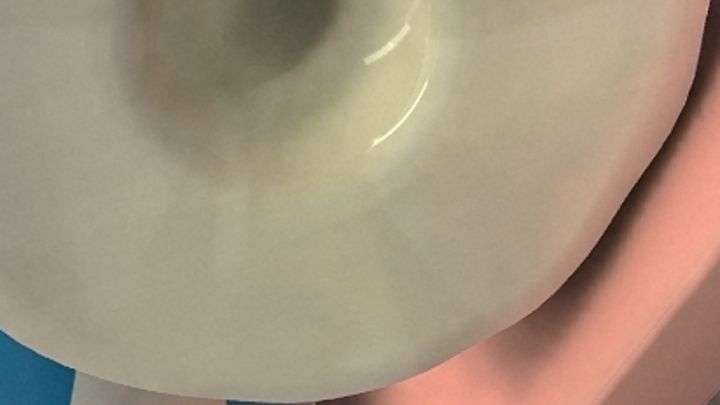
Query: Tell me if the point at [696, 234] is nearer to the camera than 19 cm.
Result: Yes.
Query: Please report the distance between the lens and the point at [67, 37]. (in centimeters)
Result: 14.0
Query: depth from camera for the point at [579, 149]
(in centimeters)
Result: 15.4
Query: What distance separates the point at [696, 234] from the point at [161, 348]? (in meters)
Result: 0.071
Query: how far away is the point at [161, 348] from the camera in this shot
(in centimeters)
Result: 16.2
